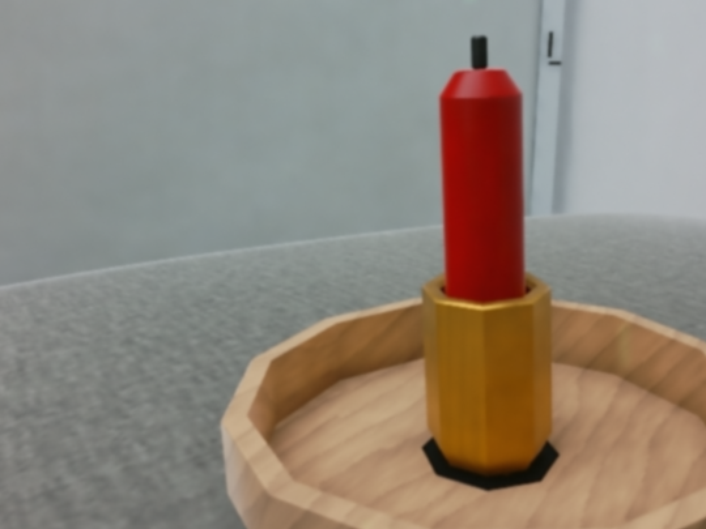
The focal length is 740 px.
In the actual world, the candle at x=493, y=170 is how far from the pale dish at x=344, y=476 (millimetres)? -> Approximately 43 mm.
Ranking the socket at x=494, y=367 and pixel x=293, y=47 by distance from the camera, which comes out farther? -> My answer is pixel x=293, y=47.
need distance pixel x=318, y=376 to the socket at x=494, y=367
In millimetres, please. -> My estimate is 37 mm.
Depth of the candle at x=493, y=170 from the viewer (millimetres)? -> It's 85 mm away.
